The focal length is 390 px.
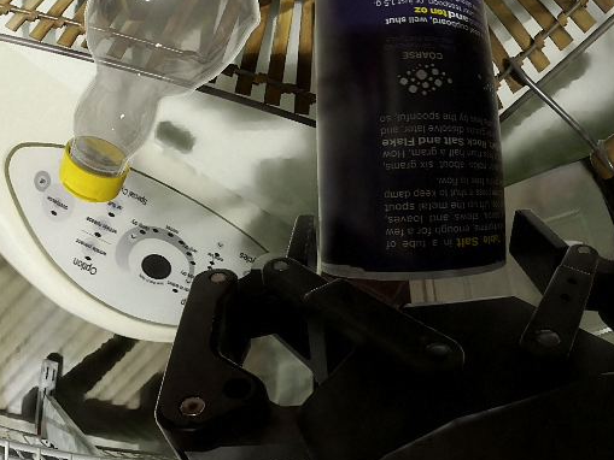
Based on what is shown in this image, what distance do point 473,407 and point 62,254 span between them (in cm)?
35.4

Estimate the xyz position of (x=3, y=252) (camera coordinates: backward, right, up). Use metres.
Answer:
(-0.310, -0.304, -0.024)

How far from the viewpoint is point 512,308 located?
9.1 centimetres

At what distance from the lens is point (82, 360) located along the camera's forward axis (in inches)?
21.16

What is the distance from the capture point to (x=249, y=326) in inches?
4.57

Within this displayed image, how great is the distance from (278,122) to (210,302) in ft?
0.861

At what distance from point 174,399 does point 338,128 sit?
113mm

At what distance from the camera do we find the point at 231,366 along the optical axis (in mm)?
80

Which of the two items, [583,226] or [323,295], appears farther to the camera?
[583,226]

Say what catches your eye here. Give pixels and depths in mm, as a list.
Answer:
- dark canister [387,190]: 135 mm

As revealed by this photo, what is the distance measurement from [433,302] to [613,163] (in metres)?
0.154

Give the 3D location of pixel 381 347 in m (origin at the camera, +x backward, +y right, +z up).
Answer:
(-0.079, 0.015, -0.025)

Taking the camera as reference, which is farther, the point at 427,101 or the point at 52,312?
the point at 52,312

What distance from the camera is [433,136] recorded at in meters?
0.130

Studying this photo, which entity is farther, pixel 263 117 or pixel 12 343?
pixel 12 343

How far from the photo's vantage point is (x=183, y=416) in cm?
6.8

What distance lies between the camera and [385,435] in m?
0.064

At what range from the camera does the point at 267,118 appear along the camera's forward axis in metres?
0.334
